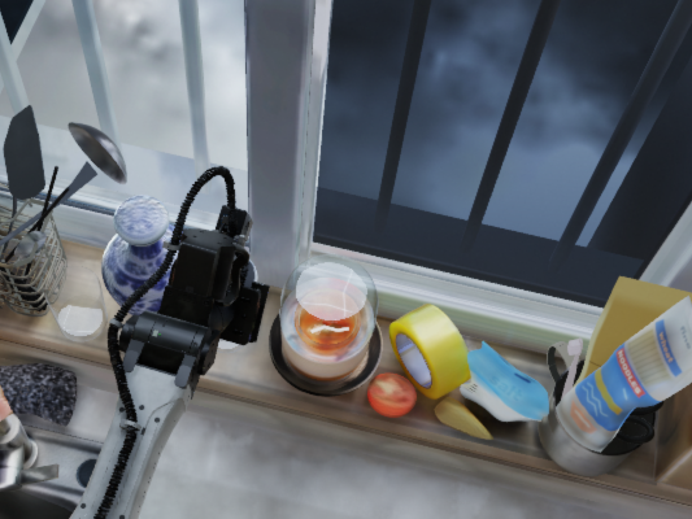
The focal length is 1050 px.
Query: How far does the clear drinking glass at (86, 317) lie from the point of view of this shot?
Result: 132 centimeters
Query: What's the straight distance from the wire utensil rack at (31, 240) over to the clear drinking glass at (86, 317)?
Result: 12 centimeters
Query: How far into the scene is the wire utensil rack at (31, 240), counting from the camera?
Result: 127 centimeters
